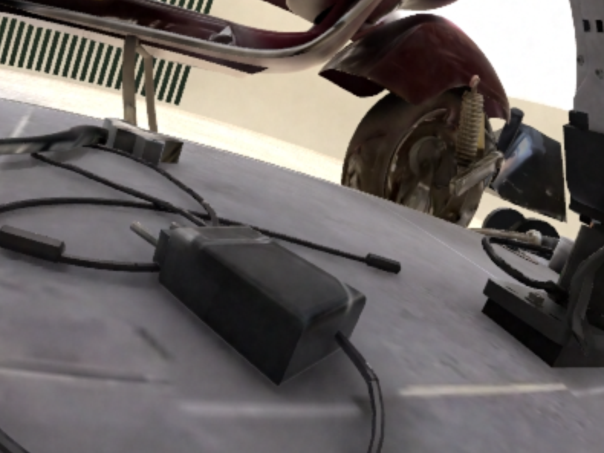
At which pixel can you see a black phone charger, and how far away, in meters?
(240, 288), 0.130 meters

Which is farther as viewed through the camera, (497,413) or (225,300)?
(497,413)

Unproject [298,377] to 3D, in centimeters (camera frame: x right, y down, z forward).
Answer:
(0.0, 4.4, 13.3)

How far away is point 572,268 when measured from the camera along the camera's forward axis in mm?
298

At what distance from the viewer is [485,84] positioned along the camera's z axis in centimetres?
97.4

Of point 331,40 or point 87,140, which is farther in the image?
point 331,40

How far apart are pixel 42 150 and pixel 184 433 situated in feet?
0.68

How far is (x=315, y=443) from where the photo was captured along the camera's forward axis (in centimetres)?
10.6

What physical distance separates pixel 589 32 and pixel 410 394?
0.24 m

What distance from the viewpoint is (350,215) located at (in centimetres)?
43.2

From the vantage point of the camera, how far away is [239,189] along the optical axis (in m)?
0.36

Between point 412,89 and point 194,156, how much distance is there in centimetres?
57.6

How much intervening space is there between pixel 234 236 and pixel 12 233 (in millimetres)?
74

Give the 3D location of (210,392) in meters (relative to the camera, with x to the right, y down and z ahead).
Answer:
(-0.022, 0.041, 0.110)

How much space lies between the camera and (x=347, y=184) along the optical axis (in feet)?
3.15

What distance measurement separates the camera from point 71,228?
17.0cm

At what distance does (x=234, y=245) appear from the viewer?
0.15m

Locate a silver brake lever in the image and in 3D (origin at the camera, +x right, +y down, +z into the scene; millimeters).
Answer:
(152, 150), at (-104, -55, 319)

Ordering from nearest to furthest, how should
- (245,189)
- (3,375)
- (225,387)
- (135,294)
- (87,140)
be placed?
(3,375)
(225,387)
(135,294)
(87,140)
(245,189)
